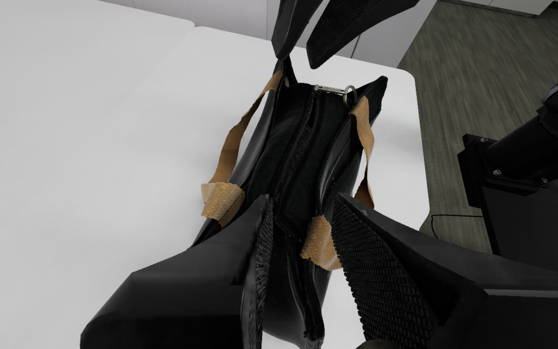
Compared with point 441,154, is point 187,151 closer to the camera?
Yep.
Compared with point 32,290, is point 293,1 closer to the camera?
Yep.
Compared with point 4,0, is point 2,104 closer to the camera?
Yep.
What's the z-distance of point 167,62 from the camera? I need it in m. No need to be exact. Use a full sentence.
Point 167,62 is at a depth of 0.48 m.
How far is point 32,290 located from point 167,62? I need it in m. No need to be exact. Use a full sentence.
A string stretched from point 32,290 to point 167,62 would measure 0.47 m.
